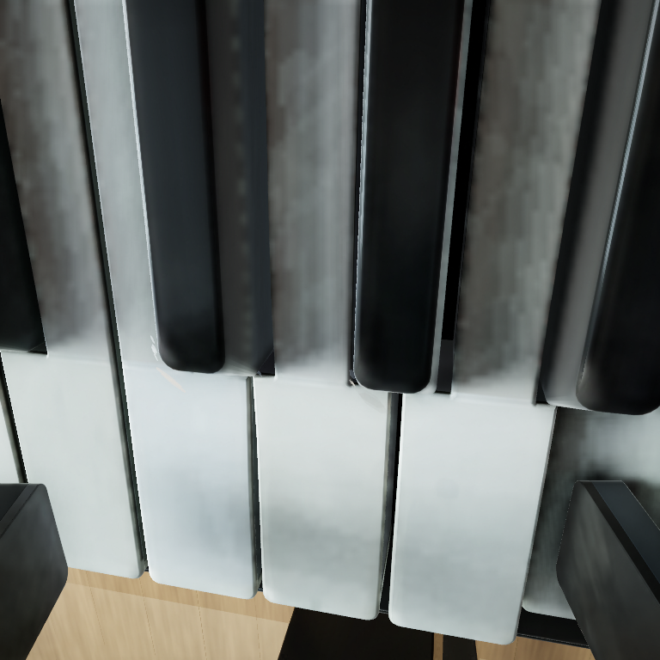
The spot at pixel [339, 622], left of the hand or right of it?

right

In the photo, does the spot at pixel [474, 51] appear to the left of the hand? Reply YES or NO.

NO

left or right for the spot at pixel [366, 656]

right

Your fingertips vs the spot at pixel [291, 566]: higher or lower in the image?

higher

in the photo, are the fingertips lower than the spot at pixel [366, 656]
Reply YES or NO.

NO

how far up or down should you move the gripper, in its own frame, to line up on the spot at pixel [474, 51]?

up: 0.074 m

